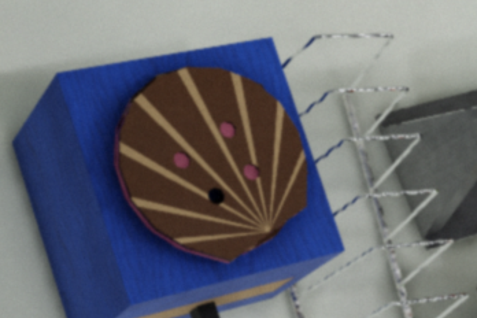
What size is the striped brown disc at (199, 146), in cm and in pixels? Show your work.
Physical span ~ 10.9 cm
Opposite edges: (152, 82), (265, 236)
Span in the image = sqrt((265 - 152)**2 + (236 - 82)**2) = 191 px
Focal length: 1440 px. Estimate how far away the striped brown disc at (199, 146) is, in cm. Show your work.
Distance from the camera = focal length * physical span / span in the image = 1440 * 10.9 / 191 = 82.2 cm
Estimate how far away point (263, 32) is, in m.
1.020
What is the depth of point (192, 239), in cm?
80.7
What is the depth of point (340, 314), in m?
0.984
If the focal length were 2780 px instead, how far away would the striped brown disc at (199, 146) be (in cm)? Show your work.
Distance from the camera = focal length * physical span / span in the image = 2780 * 10.9 / 191 = 158.6 cm
